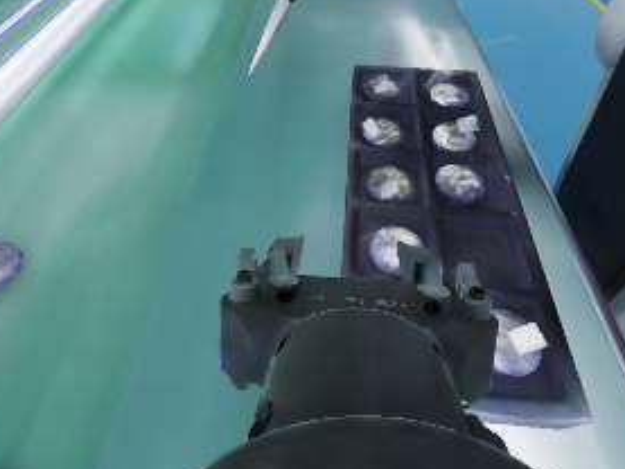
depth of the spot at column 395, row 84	387 millimetres
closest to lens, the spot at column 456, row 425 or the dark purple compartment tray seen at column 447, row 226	the spot at column 456, row 425
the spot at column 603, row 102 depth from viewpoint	356 millimetres
